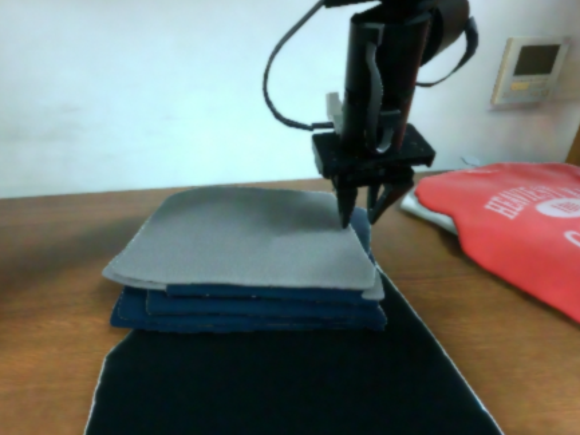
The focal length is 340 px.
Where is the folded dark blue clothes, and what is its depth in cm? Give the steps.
Pixel: (248, 305)
Endpoints: (114, 308), (381, 308)
Size in the image = 381 - 114 = 267 px
Physical size ≈ 26.0 cm
Depth = focal length × physical size / size in the image = 340 × 26.0 / 267 = 33.1 cm
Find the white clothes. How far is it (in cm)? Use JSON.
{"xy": [409, 205], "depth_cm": 57.8}
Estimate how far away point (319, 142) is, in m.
0.342
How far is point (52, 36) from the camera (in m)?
0.608
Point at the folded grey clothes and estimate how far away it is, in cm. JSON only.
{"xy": [196, 245], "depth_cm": 37.9}
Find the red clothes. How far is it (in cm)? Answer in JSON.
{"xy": [525, 241], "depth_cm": 43.6}
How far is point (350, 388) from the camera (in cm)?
27.4
